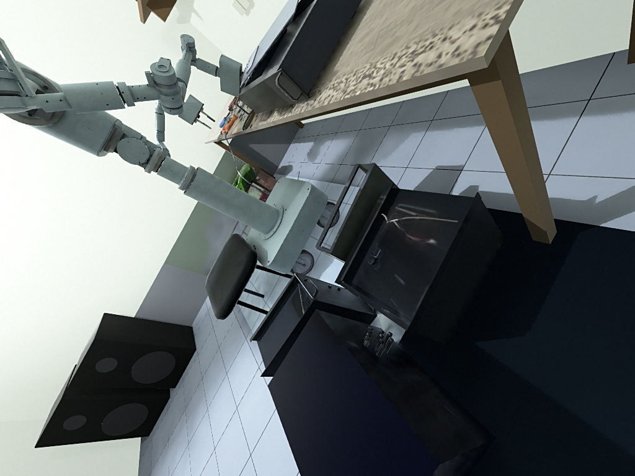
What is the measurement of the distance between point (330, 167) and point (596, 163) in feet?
4.784

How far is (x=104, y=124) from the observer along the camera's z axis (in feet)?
2.968

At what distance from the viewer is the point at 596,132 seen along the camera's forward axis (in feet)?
2.620

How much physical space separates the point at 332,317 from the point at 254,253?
0.681m

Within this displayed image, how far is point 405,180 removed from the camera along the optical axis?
51.66 inches

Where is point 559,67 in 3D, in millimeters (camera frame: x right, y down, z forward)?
(994, -699, 966)

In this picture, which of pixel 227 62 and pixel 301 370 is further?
pixel 227 62

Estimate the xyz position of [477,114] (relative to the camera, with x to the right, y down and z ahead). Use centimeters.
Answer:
(78.6, -60.7, 115.4)

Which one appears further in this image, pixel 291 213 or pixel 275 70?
pixel 291 213

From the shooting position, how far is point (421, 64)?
37.5 cm

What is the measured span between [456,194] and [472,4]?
83.9 cm

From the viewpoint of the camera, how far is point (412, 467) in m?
0.463

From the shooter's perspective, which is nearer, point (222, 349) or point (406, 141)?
point (406, 141)

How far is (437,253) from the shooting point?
0.711 meters

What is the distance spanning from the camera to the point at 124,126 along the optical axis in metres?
1.320

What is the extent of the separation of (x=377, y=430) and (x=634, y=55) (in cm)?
141.0

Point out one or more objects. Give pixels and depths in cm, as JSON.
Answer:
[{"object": "grey cover", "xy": [282, 21], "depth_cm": 77.6}, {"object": "black stool", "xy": [229, 262], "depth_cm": 150.0}]

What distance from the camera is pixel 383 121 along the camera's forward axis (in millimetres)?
1669
